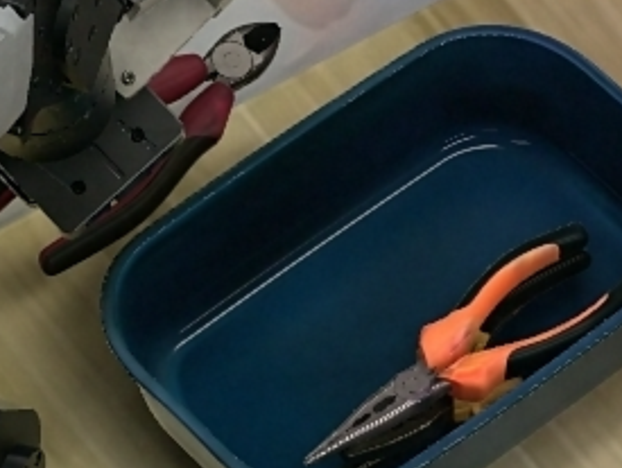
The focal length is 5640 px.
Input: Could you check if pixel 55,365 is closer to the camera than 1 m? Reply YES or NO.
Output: NO.
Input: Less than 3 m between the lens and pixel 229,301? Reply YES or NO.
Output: YES.
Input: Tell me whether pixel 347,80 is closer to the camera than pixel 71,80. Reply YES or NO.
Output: NO.
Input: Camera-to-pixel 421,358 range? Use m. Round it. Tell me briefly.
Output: Roughly 2.3 m from the viewpoint.
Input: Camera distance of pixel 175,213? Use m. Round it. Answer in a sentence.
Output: Its depth is about 2.3 m.
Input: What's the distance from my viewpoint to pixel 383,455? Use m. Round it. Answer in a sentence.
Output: That's 2.3 m.
